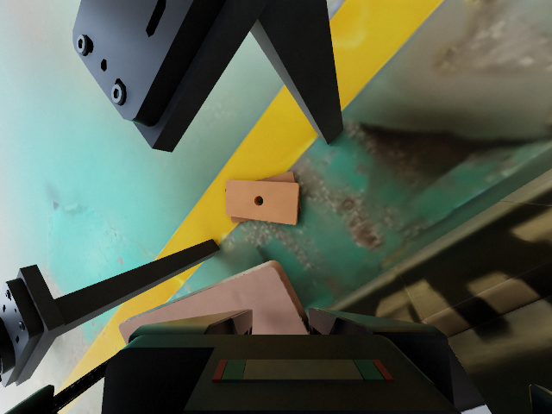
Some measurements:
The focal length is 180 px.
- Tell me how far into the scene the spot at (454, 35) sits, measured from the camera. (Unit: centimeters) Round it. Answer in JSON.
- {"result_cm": 30}
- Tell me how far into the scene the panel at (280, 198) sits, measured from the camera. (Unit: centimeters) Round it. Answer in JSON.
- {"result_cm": 44}
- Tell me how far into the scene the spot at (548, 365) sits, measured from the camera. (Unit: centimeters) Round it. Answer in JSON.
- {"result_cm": 9}
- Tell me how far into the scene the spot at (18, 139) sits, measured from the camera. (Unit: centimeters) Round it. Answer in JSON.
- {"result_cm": 104}
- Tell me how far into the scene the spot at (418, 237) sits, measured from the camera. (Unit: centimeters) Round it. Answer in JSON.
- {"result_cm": 35}
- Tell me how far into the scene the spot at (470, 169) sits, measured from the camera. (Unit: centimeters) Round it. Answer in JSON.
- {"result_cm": 31}
